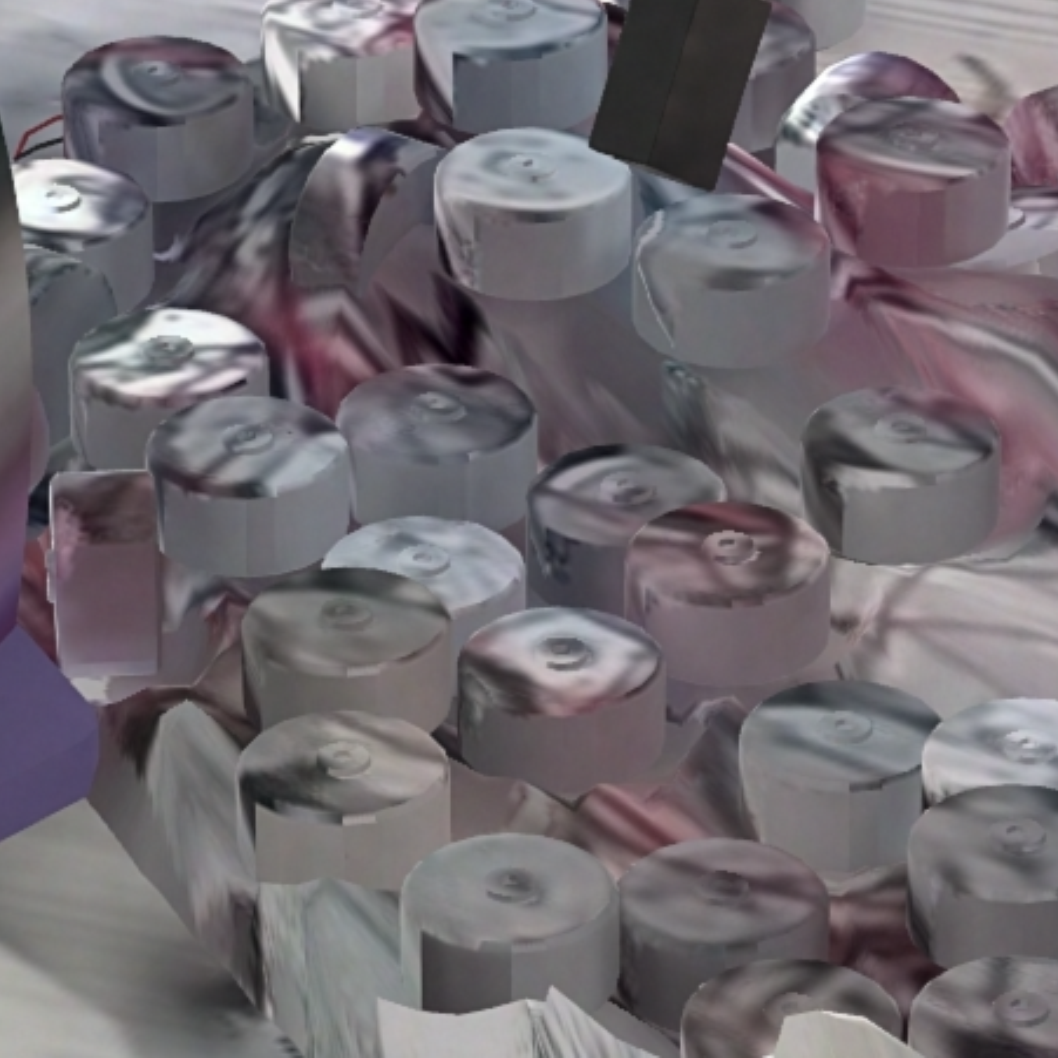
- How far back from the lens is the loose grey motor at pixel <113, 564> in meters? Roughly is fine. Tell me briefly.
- 1.12m from the camera.
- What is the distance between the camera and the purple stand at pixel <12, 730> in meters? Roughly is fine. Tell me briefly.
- 1.11m or so.
